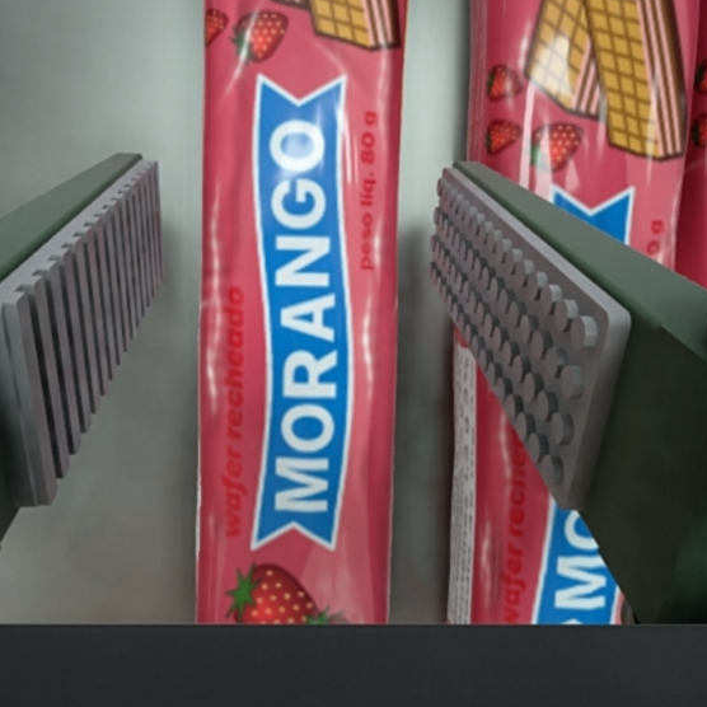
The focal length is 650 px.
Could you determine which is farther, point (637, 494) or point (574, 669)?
point (637, 494)

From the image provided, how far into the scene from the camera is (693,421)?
0.050 metres

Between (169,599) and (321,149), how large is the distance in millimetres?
112

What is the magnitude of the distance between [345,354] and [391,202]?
3.1cm

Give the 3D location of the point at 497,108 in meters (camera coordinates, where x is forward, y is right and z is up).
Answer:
(0.129, 0.028, 0.048)

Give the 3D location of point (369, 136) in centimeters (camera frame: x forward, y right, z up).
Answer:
(12.4, 0.3, 4.2)

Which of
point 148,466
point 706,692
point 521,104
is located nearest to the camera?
point 706,692

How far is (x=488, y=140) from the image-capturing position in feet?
0.431

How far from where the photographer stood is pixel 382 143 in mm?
125

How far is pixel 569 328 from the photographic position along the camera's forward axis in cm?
6.5

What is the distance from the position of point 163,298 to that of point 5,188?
1.72 inches

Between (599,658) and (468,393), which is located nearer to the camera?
(599,658)

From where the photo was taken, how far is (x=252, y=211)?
12.3cm

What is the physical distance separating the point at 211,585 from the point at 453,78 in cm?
12.4

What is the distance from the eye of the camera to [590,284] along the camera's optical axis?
65 millimetres

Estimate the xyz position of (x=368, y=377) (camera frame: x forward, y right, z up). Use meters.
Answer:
(0.130, 0.003, -0.004)

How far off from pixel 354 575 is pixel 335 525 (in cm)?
1.1

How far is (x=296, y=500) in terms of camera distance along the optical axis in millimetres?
131

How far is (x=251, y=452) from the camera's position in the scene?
12.9cm

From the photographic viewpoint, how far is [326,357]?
129mm

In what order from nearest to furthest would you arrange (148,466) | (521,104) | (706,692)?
1. (706,692)
2. (521,104)
3. (148,466)

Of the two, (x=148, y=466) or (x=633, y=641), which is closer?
(x=633, y=641)
